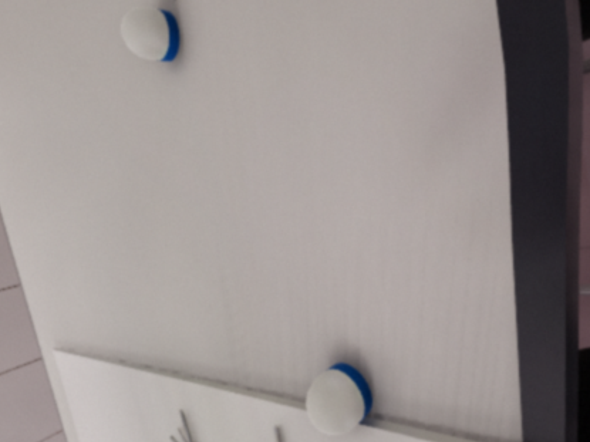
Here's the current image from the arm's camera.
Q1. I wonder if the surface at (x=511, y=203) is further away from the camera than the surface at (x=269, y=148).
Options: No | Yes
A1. No

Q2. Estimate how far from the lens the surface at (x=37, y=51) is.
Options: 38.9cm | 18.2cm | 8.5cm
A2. 38.9cm

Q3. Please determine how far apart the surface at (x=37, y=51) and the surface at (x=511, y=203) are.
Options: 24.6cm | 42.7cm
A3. 42.7cm

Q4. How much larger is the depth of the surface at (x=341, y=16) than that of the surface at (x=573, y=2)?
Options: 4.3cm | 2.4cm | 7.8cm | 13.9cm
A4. 4.3cm

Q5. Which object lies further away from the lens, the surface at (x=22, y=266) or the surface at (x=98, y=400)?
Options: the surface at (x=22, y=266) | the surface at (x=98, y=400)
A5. the surface at (x=22, y=266)

